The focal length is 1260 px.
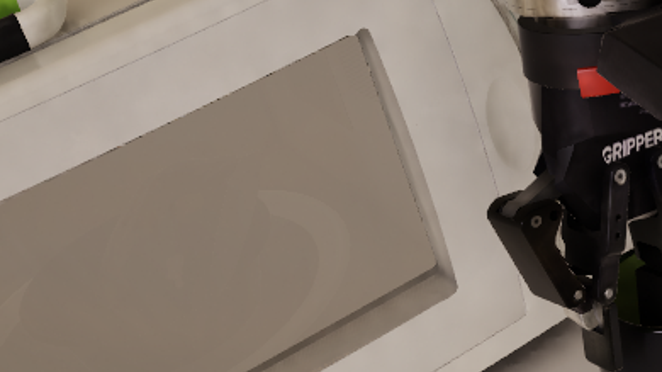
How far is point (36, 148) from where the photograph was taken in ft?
2.085

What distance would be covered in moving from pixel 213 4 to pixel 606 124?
21.6cm

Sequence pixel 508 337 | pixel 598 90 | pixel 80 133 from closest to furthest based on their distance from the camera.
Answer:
pixel 598 90 → pixel 80 133 → pixel 508 337

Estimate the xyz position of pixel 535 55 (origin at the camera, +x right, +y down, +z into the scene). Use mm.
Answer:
(90, -57, 553)

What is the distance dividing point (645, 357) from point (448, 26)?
215 mm

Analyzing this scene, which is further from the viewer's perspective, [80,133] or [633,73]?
[80,133]

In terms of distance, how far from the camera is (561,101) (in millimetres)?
553

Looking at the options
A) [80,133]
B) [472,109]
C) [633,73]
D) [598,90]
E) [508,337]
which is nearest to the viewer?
[633,73]

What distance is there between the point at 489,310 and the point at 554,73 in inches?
10.27

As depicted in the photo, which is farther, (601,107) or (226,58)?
(226,58)

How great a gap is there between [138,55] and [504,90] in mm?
221

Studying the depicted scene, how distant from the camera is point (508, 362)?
2.681 ft

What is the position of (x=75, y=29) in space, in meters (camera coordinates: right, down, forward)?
(-0.133, -0.081, 0.668)

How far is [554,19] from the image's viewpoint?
54.6 cm

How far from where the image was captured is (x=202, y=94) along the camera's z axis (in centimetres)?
65.9

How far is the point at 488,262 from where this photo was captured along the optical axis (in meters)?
0.765

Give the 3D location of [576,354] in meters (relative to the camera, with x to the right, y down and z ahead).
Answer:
(0.156, 0.107, 0.800)

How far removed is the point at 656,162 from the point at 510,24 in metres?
0.177

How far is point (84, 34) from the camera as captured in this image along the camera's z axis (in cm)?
65.7

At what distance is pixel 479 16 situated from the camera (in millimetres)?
714

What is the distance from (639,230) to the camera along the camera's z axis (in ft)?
2.010

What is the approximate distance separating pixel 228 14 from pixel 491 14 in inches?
6.25

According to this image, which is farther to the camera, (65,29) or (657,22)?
(65,29)
